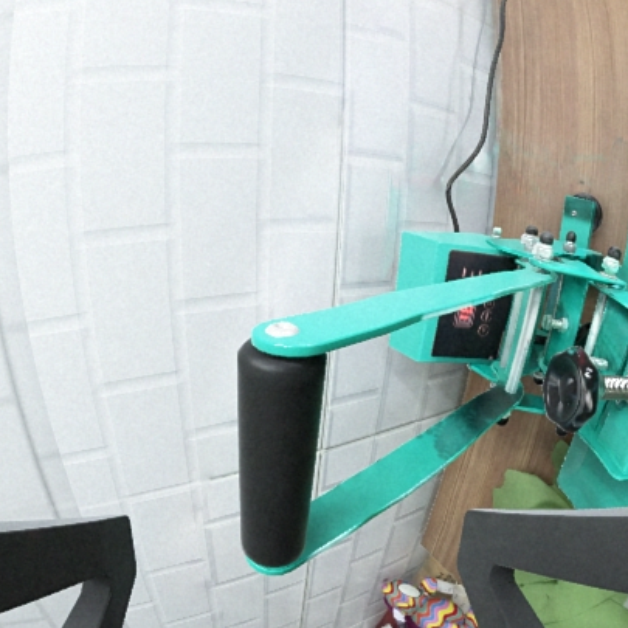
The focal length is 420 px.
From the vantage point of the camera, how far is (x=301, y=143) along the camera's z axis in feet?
1.344

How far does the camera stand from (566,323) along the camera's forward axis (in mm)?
315

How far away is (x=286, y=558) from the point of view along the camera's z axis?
13.9 cm

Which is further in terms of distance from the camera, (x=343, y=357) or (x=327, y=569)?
(x=327, y=569)

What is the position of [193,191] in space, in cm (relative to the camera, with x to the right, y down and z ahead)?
(-11.2, -11.8, 37.1)

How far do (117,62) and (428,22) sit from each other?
1.245 feet

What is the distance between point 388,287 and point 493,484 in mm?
351

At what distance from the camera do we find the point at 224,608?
57.4 cm

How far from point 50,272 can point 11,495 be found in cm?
27.6

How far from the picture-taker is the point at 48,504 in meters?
0.386

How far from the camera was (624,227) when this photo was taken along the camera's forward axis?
375 mm

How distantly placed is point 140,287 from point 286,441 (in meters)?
0.306

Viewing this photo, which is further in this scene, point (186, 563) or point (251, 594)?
point (251, 594)

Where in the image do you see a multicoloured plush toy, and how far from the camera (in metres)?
(424, 616), 0.653 metres

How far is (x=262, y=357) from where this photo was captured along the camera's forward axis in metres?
0.113

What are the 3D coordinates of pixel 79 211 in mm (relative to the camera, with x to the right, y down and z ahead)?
(-205, -97, 323)

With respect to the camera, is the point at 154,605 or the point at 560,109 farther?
the point at 154,605

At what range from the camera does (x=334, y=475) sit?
1.928 ft
